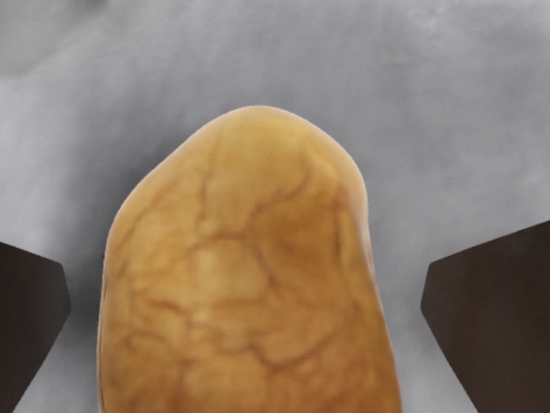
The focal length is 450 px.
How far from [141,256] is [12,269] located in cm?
2.1

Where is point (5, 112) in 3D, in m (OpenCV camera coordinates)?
(-0.080, -0.028, 0.131)

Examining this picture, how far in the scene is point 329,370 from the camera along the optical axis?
0.061 m

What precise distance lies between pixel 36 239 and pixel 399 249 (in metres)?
0.096

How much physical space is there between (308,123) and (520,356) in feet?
0.162

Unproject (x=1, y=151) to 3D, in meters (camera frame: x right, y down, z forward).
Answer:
(-0.079, -0.016, 0.126)

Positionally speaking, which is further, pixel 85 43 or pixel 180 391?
pixel 85 43

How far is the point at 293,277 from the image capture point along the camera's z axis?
66 mm

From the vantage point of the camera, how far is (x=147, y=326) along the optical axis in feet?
0.208

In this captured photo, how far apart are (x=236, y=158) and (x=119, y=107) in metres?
0.076

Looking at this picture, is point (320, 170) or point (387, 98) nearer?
point (320, 170)

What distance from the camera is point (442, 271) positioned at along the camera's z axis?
0.280ft

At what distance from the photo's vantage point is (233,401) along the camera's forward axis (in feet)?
0.194

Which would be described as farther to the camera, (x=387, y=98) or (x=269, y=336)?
(x=387, y=98)

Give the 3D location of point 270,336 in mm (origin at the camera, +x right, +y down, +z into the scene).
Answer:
(-1, 18, 62)

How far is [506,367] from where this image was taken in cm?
6.6

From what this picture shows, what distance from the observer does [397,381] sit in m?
0.063

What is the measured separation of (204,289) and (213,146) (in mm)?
24

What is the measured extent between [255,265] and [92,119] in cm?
9.0

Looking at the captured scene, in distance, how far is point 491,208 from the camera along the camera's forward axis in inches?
5.00

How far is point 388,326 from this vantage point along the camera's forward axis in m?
0.114
